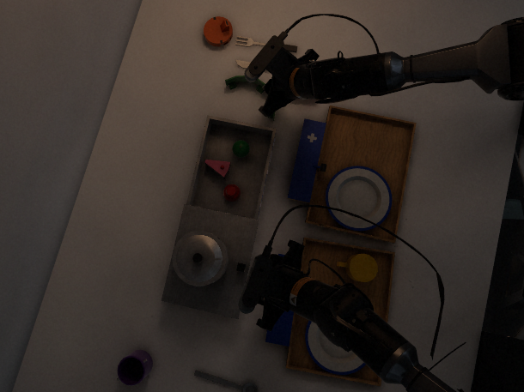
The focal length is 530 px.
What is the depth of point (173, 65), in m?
1.100
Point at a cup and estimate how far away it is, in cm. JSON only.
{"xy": [363, 263], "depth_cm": 94.2}
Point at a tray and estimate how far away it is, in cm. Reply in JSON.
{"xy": [392, 156], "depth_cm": 102.3}
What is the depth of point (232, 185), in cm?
101.3
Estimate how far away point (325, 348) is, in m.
0.958
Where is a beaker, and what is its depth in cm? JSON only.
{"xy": [130, 376], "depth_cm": 96.3}
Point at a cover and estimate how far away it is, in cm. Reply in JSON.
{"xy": [202, 264], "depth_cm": 89.9}
